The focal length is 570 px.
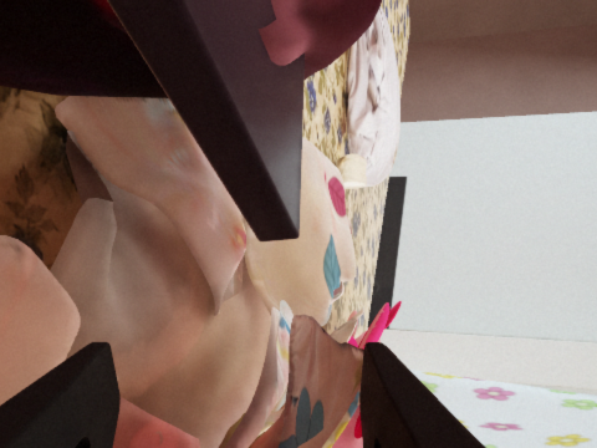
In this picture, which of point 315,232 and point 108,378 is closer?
point 108,378

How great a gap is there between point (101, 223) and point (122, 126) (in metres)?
0.066

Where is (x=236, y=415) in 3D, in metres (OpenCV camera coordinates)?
(-0.034, 0.105, 0.312)

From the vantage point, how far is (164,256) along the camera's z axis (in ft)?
0.747

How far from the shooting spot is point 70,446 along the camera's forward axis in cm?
7.5

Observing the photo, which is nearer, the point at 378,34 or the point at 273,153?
the point at 273,153

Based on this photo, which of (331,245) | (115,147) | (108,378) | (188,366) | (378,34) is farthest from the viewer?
(378,34)

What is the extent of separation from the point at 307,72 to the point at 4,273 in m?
0.133

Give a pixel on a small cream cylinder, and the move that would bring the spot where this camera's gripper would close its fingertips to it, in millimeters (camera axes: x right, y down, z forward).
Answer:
(348, 167), offset (60, -82, 476)

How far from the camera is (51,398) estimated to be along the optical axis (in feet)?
0.230

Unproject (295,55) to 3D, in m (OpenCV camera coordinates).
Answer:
(-0.001, -0.048, 0.161)

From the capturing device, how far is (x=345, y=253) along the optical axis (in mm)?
327

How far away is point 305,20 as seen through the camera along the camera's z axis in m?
0.185

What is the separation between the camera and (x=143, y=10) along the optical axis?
9.2 centimetres

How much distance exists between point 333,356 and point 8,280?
3.83 inches

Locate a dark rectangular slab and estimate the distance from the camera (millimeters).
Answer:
[265, 136], 132 millimeters

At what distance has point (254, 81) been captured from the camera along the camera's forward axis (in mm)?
127

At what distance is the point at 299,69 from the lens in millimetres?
180
